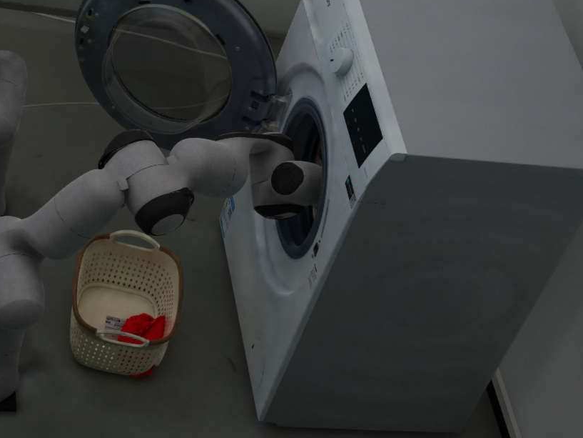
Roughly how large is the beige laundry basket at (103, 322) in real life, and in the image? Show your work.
Physical span ≈ 32.2 cm
Opposite edges: (122, 374), (132, 230)
Apparent span = √((132 − 122)² + (374 − 230)²) = 144 px
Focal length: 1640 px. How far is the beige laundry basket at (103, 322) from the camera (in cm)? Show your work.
Depth = focal length × physical span ÷ apparent span = 1640 × 32.2 ÷ 144 = 366.7 cm
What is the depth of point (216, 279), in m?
3.834
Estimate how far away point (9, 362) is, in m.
3.354
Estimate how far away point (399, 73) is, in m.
3.159
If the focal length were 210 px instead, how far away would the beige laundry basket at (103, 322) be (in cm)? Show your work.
Depth = focal length × physical span ÷ apparent span = 210 × 32.2 ÷ 144 = 47.0 cm
